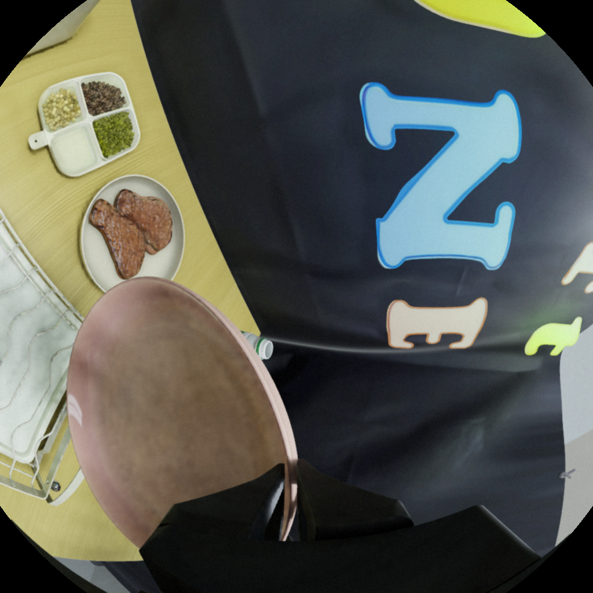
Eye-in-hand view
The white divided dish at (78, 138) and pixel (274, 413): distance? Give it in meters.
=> Straight-line distance, the white divided dish at (78, 138) to pixel (274, 413): 0.438m.
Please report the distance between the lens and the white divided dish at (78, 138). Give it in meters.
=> The camera sees the white divided dish at (78, 138) at a depth of 0.214m.
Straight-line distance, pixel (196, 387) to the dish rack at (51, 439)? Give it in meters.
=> The actual distance between pixel (196, 387) and the dish rack at (51, 439) is close to 0.330m.
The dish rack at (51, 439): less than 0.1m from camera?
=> No.
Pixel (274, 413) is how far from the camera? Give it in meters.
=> Pixel (274, 413) is at a depth of 0.092m.
